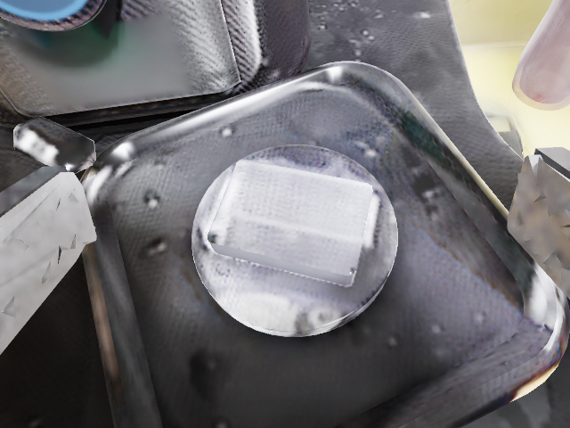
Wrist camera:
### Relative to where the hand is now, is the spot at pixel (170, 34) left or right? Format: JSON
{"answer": "left"}

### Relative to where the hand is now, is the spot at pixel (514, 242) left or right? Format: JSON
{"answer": "right"}

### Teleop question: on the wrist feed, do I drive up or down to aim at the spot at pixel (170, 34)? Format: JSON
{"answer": "up"}

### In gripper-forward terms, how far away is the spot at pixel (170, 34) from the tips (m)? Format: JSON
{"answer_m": 0.09}

